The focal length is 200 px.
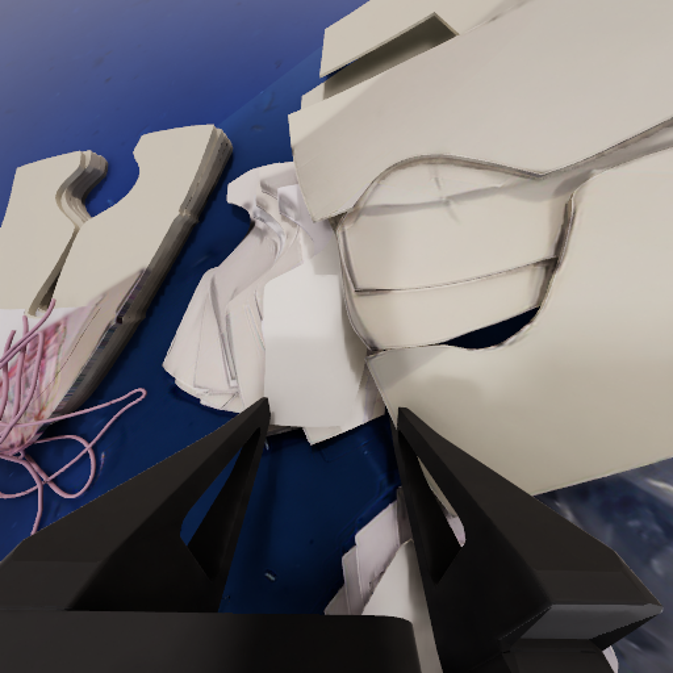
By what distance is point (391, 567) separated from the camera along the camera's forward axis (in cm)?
9.2

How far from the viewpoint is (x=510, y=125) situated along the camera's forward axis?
103 mm

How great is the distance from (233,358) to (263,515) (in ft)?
0.33

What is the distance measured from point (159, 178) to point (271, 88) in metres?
0.16

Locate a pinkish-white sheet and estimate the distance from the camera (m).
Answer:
(287,262), 0.147 m

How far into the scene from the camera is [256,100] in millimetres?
228

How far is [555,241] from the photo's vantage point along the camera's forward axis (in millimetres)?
94

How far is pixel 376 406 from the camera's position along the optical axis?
0.417 feet

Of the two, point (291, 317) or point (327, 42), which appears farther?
point (327, 42)

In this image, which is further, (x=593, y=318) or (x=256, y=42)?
(x=256, y=42)

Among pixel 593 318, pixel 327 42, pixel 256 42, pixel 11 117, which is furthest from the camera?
pixel 11 117

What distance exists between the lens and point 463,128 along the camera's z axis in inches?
4.28

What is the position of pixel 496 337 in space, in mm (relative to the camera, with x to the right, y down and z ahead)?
(100, 0, 128)

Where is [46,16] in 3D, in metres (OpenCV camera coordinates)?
(-0.579, -0.639, 0.409)

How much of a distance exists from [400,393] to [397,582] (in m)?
0.08

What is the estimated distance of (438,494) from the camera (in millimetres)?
100

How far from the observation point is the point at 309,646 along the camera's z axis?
0.03m

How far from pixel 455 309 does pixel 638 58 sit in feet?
0.46
